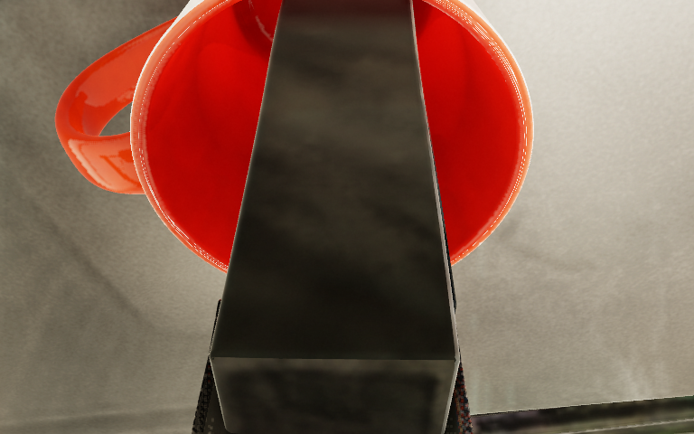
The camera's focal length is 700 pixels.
Looking through the camera, the spot at pixel x=428, y=426 is about 82 millimetres away.
Seen from the camera, the spot at pixel x=661, y=155 lies at a depth of 294 millimetres.
Relative to the camera, the spot at pixel x=595, y=382 is deeper than the spot at pixel x=55, y=167 by 100 millimetres.
Weighing the spot at pixel x=37, y=417 against the spot at pixel x=606, y=70 for camera distance, the nearer is the spot at pixel x=606, y=70.
From the spot at pixel x=595, y=382 to the spot at pixel x=55, y=167 it is 302 millimetres.
The depth at the spot at pixel x=596, y=42 is 261 millimetres.
Measured in 3D, the distance from the spot at pixel x=596, y=42 to the spot at pixel x=606, y=70 is 13 millimetres.
